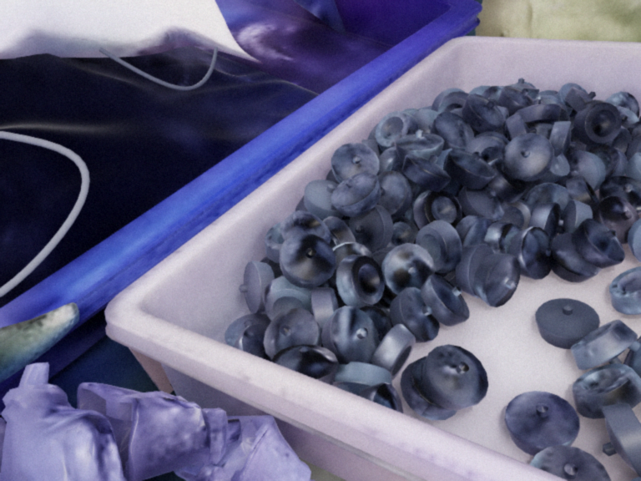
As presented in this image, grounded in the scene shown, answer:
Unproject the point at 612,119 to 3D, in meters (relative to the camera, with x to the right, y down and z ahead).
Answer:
(0.181, -0.075, 0.378)

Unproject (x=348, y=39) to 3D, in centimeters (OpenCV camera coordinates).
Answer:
(2.9, -20.6, 62.8)

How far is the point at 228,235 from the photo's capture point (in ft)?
1.068

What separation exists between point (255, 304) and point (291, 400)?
0.111 m

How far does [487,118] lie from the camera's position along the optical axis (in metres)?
0.380

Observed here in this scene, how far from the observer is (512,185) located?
34.5cm

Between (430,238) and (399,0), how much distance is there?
1.136 ft

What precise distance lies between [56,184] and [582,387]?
0.293 metres

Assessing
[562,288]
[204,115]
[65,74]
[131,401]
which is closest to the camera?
[131,401]

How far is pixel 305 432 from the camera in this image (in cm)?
24.7

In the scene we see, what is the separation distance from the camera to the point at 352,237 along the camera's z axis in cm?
33.4

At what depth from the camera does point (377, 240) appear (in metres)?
0.332

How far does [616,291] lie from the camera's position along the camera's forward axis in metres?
0.299

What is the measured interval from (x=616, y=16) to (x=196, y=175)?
40.2cm

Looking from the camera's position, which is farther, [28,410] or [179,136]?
[179,136]

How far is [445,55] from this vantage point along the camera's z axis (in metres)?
0.496

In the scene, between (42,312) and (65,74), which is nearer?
(42,312)
